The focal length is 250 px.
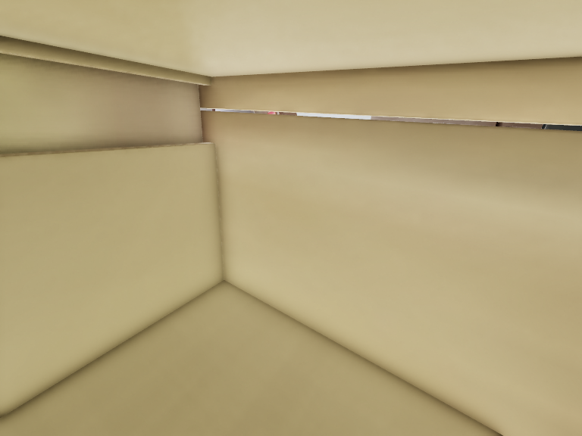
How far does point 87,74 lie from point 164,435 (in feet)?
0.83

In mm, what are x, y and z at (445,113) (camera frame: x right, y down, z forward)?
(87, -59, 139)

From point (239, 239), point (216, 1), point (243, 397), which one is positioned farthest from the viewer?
point (239, 239)

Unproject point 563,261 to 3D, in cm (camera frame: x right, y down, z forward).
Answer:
(14.3, 2.3, 12.9)

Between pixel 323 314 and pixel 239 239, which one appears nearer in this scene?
pixel 323 314

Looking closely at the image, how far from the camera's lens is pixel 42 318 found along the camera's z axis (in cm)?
17.2

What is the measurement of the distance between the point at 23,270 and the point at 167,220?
97 mm

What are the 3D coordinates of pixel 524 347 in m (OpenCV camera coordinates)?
(0.142, 0.079, 0.150)

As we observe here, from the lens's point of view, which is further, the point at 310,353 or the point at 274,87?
the point at 310,353

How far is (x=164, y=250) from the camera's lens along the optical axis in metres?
0.24

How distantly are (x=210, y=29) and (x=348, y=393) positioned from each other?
0.25 metres

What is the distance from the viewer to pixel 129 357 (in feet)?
0.69

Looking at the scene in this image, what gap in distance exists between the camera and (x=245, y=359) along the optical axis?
0.708 ft

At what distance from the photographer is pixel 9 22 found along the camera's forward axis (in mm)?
105

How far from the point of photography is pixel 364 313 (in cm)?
20.9

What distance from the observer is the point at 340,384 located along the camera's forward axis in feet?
0.66

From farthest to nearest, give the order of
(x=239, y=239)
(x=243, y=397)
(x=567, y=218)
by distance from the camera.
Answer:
(x=239, y=239) > (x=243, y=397) > (x=567, y=218)

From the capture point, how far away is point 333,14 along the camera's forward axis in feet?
0.26

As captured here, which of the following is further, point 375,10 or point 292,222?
point 292,222

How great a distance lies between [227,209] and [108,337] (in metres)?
0.15

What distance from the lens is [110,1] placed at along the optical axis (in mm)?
78

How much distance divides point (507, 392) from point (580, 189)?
0.14 meters

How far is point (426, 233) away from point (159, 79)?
0.25m
